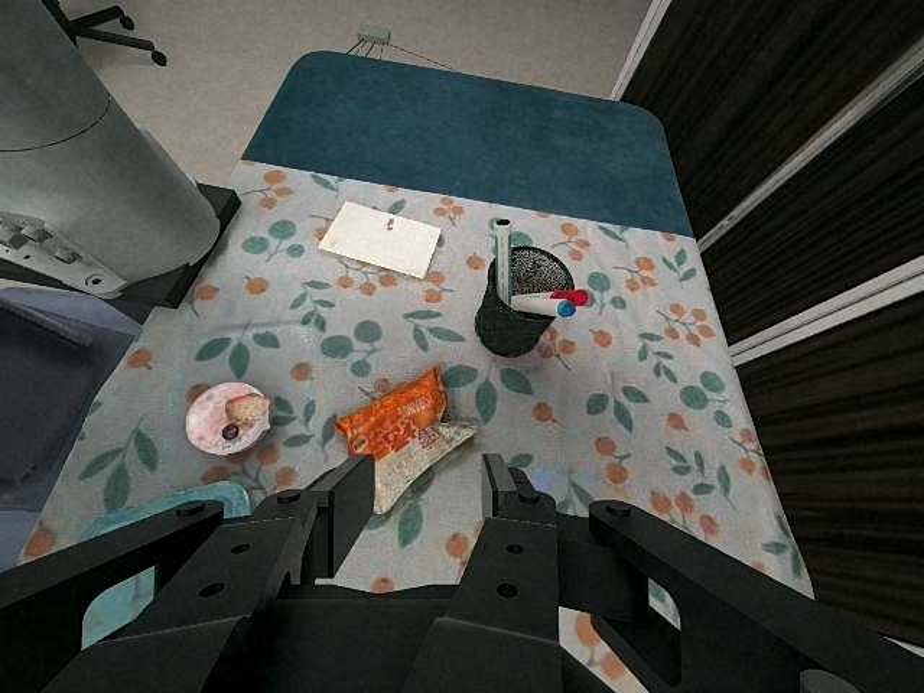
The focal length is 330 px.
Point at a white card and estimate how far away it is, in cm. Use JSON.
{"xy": [413, 257], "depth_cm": 43.8}
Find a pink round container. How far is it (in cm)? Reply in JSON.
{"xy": [244, 406], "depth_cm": 30.0}
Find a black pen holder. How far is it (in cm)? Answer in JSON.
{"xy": [523, 334], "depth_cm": 34.5}
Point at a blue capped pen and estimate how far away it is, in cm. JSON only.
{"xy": [552, 309], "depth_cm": 29.6}
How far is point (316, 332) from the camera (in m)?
0.381
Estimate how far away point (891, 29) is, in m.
0.625
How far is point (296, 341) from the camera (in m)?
0.374
